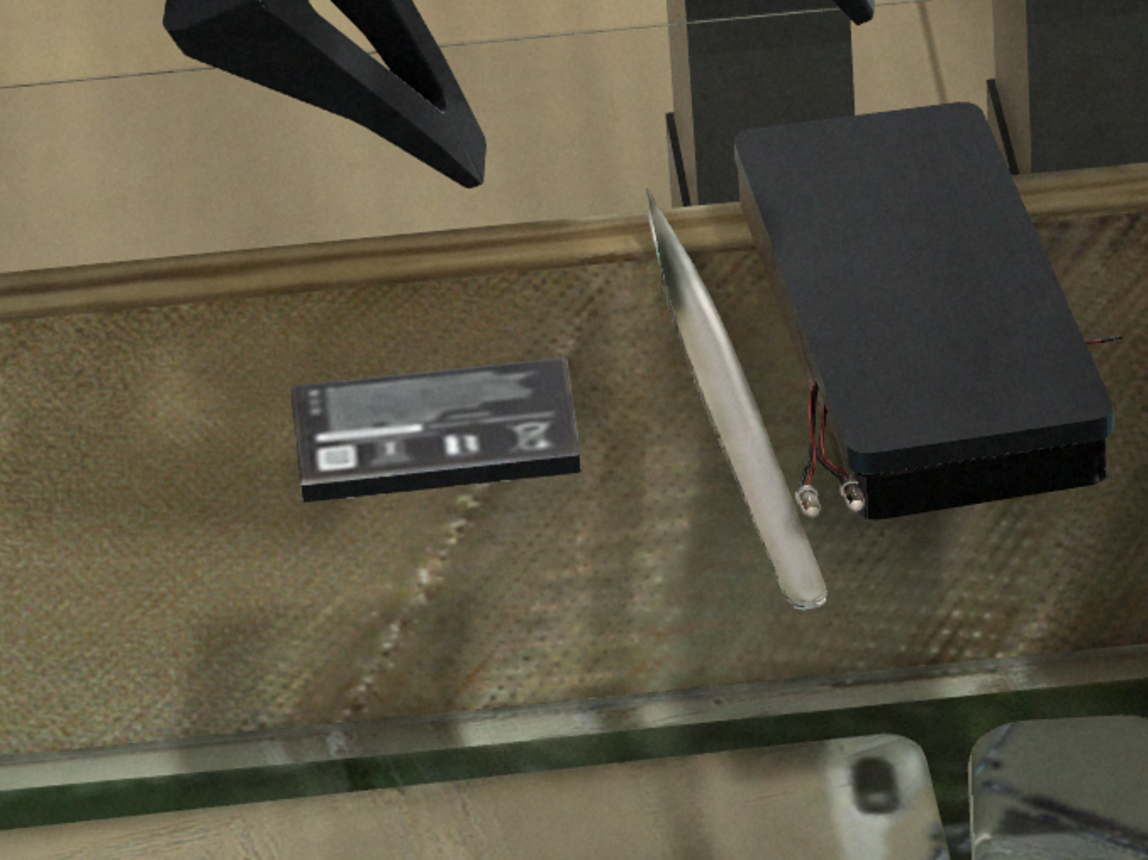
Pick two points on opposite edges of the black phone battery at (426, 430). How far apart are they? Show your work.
True span ≈ 5.3 cm
Edges: (295, 444), (574, 415)
Apparent span = √((574 − 295)² + (444 − 415)²) = 281 px
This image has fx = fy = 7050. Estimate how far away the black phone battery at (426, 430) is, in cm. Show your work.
Distance from the camera = focal length × true span / apparent span = 7050 × 5.3 / 281 = 133.0 cm
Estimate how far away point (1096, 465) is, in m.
1.311
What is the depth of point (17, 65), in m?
3.219
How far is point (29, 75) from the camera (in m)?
3.211
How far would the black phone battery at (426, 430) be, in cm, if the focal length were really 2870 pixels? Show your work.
Distance from the camera = focal length × true span / apparent span = 2870 × 5.3 / 281 = 54.1 cm
